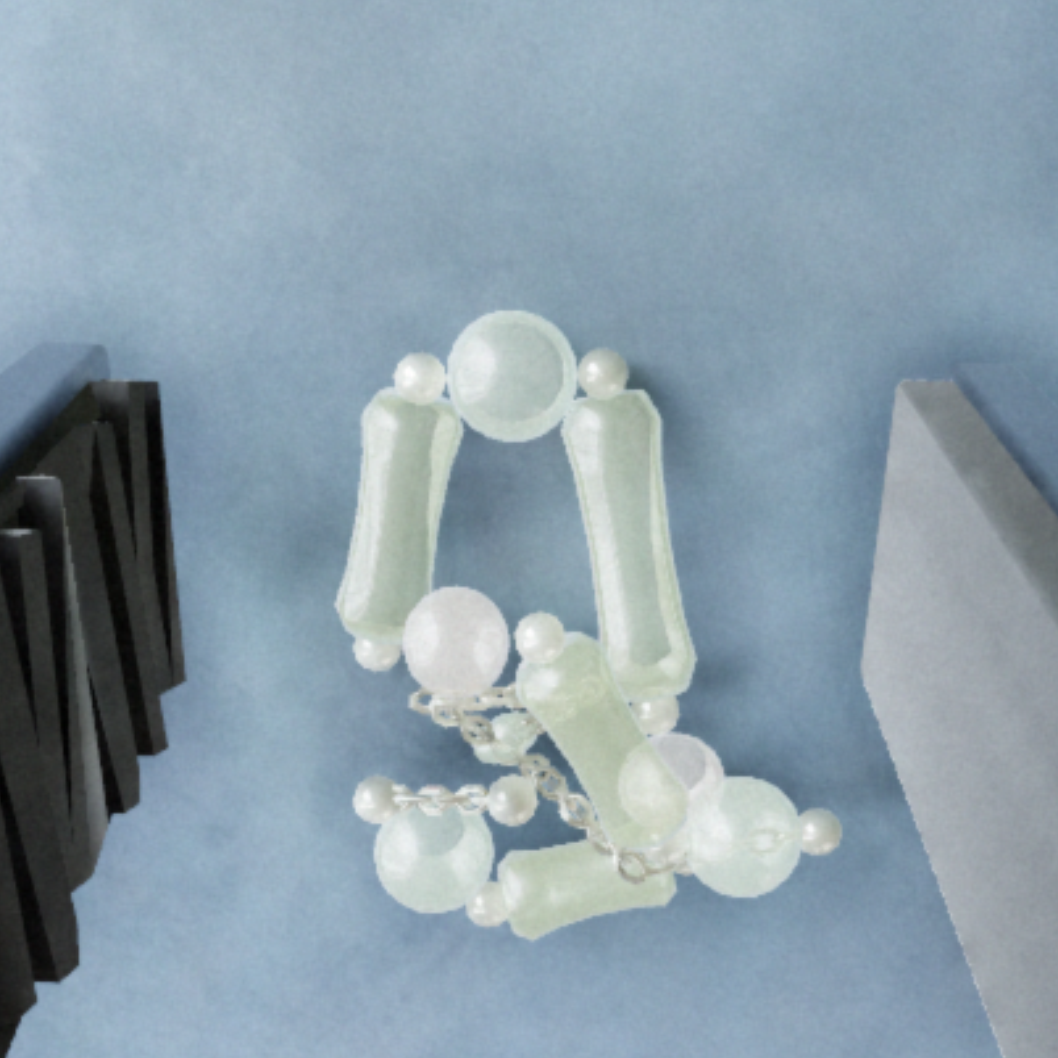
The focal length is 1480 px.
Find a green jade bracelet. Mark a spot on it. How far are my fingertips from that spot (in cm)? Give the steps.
Where the fingertips would meet: pixel (527, 525), depth: about 8.7 cm
Green jade bracelet: pixel (743, 846), depth: about 9.4 cm
Forward = object depth - fingertip depth = 9.4 - 8.7 = 0.7 cm
Right of the fingertips: about 1.3 cm
Down from the fingertips: about 2.0 cm
Total distance = sqrt(forward^2 + right^2 + down^2) = sqrt(0.7^2 + 1.3^2 + 2.0^2) = 2.5 cm
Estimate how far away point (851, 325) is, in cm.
9.2
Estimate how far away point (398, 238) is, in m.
0.09
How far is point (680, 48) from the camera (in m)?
0.09
